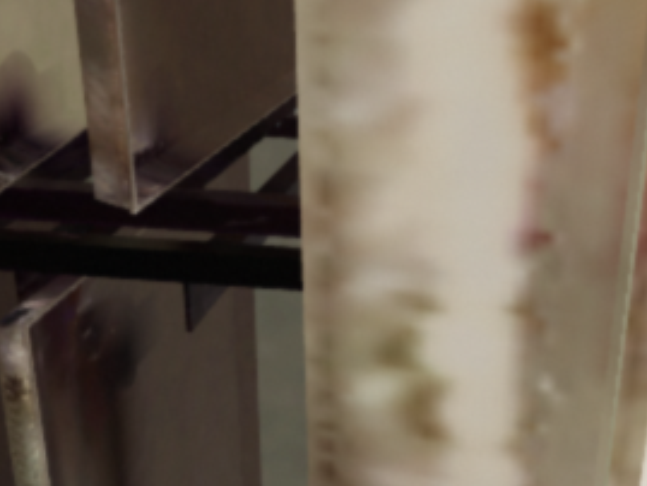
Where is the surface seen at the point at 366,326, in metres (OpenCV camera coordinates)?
(0.003, 0.005, 0.058)

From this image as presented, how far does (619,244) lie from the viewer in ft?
0.163

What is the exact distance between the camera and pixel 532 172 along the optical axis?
0.050 meters

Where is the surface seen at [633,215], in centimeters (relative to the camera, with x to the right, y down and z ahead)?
(1.7, -0.2, 4.8)

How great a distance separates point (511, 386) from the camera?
5.5 centimetres

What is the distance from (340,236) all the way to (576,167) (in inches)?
0.60

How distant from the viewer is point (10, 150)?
0.583 metres

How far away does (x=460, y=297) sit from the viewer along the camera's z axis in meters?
0.055

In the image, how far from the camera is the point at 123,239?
564 mm

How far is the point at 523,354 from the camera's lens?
0.178ft

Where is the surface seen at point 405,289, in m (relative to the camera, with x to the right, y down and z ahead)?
(0.005, 0.003, 0.056)

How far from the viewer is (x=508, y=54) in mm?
49

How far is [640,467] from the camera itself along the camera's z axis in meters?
0.053
